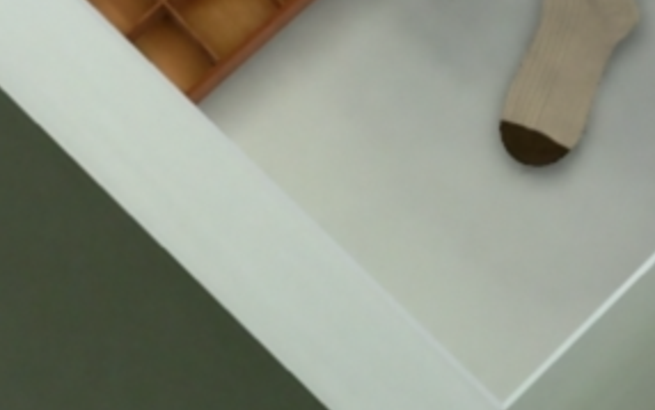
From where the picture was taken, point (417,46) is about 4.4 m away.
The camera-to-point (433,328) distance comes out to 4.4 m.
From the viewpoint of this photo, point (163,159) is 3.9 m away.
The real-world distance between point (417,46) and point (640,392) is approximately 0.5 m.
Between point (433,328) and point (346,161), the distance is 0.2 m.
